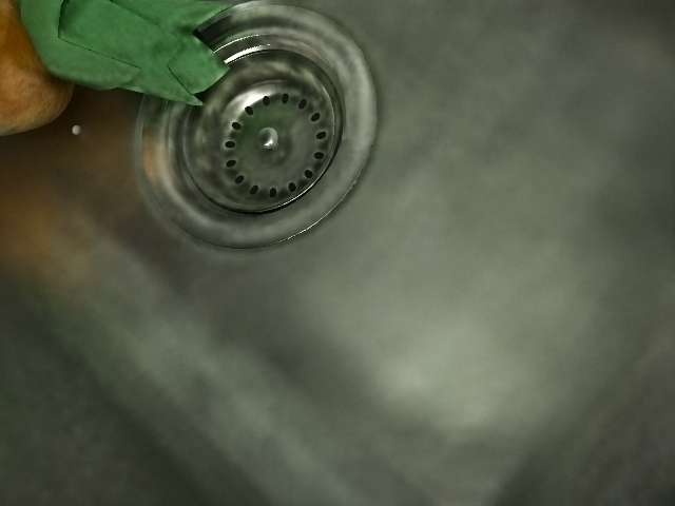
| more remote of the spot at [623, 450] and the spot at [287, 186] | the spot at [287, 186] |
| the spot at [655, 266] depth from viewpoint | 140 mm |
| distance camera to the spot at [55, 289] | 177 mm |
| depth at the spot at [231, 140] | 222 mm |
